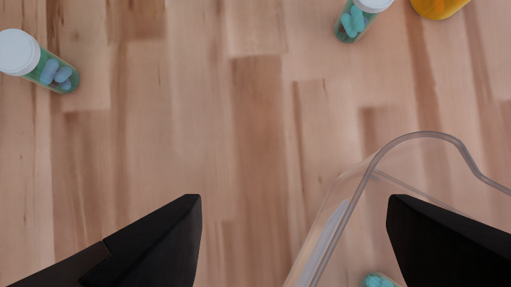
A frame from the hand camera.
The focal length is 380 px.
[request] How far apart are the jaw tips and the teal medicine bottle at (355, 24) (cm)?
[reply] 18.2 cm
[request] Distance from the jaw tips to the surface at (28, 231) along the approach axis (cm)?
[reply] 14.1 cm
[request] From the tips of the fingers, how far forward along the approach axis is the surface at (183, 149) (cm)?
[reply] 16.5 cm
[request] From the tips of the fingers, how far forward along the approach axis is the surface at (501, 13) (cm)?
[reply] 20.8 cm
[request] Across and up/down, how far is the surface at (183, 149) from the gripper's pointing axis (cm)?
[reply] 6.2 cm left and 3.7 cm down
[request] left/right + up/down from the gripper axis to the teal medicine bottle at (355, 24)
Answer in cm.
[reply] 5.5 cm right and 4.8 cm up
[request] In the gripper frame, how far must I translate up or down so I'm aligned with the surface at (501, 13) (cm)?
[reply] 5.6 cm up
